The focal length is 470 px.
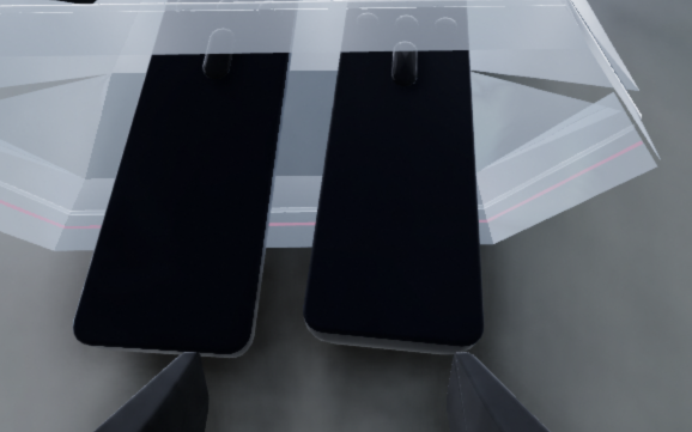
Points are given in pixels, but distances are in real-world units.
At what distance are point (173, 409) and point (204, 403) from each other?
0.057ft

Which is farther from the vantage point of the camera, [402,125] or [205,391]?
[402,125]

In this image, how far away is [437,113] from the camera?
0.397 ft

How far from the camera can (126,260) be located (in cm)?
10.0

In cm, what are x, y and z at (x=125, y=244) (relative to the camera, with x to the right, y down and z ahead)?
(-4.8, 0.6, 10.2)

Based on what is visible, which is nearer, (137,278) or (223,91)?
(137,278)

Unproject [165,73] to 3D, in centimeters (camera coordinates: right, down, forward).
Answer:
(-4.7, -3.7, 12.1)

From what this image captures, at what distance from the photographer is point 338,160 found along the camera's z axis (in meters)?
0.11

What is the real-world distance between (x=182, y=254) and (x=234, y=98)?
0.04 meters

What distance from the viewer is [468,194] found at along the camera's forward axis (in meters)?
0.11

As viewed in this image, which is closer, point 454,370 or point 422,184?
point 454,370

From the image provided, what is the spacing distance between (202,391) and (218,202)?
0.04 metres

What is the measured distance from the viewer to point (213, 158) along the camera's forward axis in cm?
11.1

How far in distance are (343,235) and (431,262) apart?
20 mm

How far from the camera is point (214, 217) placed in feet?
0.34

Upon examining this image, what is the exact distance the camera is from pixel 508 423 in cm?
6.3

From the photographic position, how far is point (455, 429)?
0.08m

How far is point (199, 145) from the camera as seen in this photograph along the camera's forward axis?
113mm

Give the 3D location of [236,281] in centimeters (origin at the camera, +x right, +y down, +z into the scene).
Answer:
(-2.3, 1.4, 9.9)

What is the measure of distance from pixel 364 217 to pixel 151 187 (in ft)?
0.16
